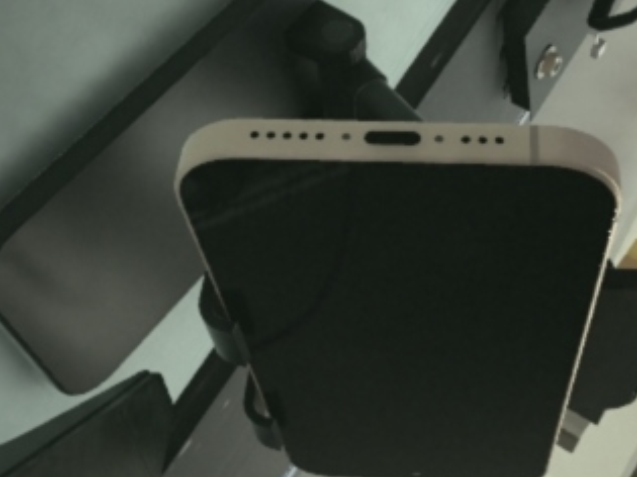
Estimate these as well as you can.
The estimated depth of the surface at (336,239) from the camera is 15 cm.
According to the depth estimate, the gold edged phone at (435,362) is 19 cm from the camera.
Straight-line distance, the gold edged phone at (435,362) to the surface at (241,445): 18 cm.
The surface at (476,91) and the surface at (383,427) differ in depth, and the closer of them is the surface at (383,427).
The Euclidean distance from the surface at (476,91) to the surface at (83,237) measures 22 cm.
